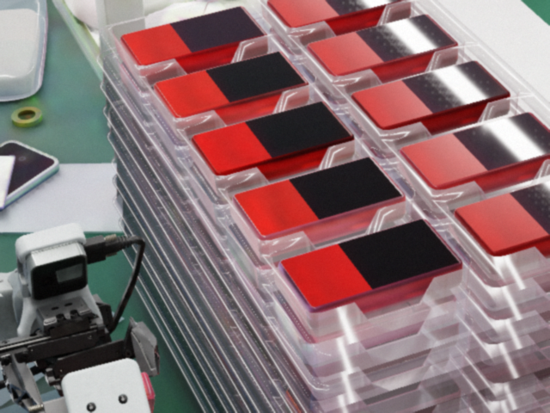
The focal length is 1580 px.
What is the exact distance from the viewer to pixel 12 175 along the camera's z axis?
5.191ft

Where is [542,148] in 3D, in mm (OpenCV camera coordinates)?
(198, -43, 1167)

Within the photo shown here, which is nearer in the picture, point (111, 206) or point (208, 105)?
point (208, 105)

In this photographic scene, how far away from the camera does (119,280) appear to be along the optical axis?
57.42 inches

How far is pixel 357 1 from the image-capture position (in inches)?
53.62

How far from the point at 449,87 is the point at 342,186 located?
156 mm

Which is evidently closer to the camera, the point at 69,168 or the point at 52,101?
the point at 69,168

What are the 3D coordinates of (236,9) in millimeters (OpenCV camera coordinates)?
(-33, -169, 1360)

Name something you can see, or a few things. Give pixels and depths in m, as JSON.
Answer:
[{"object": "small yellow tape roll", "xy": [27, 109], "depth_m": 1.694}, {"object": "smartphone", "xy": [36, 171], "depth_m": 1.587}]

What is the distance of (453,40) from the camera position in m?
1.30

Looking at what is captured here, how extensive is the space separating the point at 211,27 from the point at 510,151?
30.5cm

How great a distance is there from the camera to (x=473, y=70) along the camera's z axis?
4.134ft

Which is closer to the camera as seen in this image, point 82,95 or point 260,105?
point 260,105

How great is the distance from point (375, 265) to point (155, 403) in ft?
1.09

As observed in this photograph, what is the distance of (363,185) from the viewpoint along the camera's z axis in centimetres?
114.0

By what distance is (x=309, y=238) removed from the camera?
1.11m

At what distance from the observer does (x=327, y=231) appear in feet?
3.66

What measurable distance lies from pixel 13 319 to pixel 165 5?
2.242 ft
